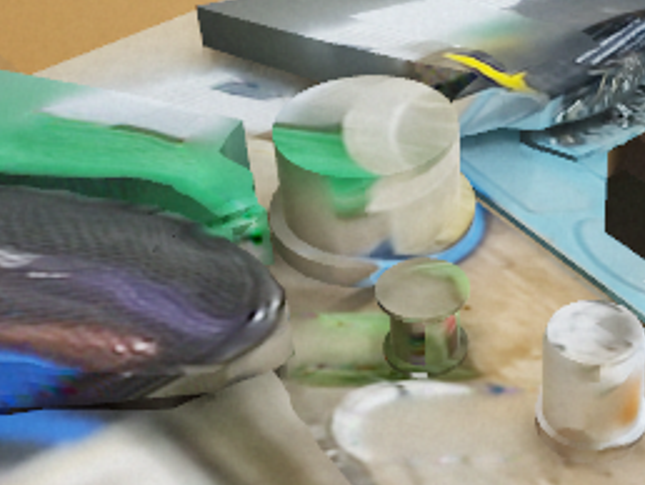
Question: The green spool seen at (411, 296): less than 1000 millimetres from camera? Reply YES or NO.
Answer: YES

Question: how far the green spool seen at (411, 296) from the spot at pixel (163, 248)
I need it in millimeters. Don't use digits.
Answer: Ninety-seven millimetres

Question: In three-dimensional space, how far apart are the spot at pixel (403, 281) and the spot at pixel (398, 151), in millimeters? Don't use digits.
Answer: Fifty-five millimetres

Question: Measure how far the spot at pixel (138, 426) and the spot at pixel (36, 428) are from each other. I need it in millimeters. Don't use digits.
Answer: Thirty-three millimetres

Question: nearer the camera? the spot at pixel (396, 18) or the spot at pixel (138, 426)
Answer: The spot at pixel (138, 426)

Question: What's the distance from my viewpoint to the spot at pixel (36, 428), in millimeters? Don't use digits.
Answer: Four hundred sixty-seven millimetres

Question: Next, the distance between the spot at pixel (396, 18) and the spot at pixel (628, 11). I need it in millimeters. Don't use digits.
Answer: One hundred three millimetres

